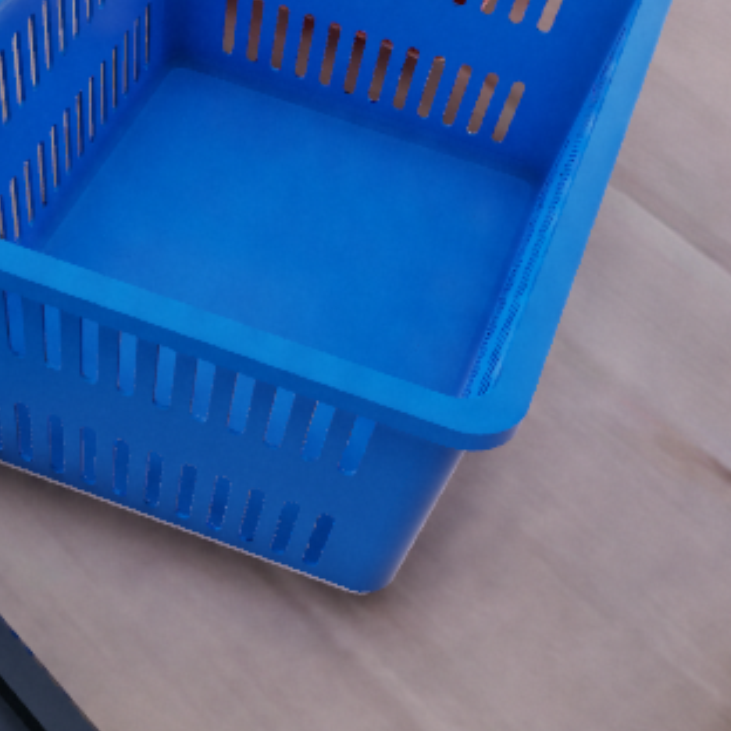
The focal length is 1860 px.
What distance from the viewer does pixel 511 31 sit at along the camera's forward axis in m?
0.40

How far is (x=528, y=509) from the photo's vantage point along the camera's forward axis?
0.35m

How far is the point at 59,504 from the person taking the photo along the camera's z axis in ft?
1.07

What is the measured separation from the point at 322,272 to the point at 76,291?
0.11m

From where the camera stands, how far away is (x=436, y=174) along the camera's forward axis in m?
0.41

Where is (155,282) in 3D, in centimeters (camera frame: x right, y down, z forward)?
(-4.1, -1.6, 36.6)

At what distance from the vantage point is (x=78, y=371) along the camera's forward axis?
296mm

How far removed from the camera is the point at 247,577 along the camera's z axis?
322mm

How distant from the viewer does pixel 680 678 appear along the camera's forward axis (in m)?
0.32

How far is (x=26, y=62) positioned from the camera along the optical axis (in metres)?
0.34

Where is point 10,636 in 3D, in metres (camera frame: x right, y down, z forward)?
(-0.054, 0.041, 0.280)

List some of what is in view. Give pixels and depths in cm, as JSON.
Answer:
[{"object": "blue basket", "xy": [230, 329], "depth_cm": 27.4}]
